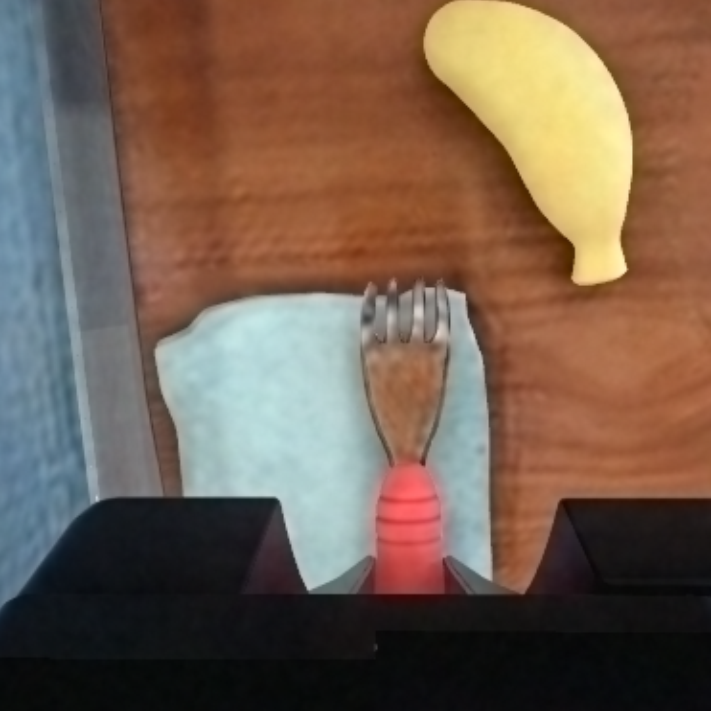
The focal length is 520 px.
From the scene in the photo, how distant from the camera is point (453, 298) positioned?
15.9 centimetres

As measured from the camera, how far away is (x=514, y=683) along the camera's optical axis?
0.122 feet

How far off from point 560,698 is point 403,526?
112mm

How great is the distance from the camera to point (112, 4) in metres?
0.163

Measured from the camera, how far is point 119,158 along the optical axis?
0.564 ft

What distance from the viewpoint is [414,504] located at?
146mm

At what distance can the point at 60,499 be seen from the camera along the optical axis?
0.172 m

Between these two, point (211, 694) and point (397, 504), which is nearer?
point (211, 694)

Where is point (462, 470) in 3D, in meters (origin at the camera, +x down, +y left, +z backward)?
(0.036, -0.037, -0.173)

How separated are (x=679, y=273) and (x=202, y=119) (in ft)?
0.547

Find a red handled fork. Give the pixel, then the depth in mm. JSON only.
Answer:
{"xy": [389, 389], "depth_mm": 149}

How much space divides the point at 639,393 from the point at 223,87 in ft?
0.569

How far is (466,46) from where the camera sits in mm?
135

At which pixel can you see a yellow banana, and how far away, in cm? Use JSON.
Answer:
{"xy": [547, 108], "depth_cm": 13.3}

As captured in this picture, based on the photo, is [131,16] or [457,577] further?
[131,16]

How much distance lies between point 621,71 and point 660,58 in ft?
0.043

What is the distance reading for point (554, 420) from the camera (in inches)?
6.99

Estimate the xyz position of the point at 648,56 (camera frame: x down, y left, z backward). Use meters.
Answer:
(-0.098, -0.096, -0.152)

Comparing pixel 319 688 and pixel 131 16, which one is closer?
pixel 319 688
